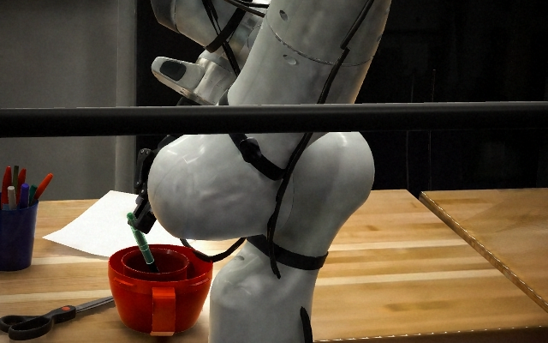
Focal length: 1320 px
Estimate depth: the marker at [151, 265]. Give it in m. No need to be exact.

I'd estimate 1.7 m.

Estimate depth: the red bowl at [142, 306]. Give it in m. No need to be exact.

I'd estimate 1.7 m.

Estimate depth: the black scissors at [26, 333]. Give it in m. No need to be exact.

I'd estimate 1.6 m.

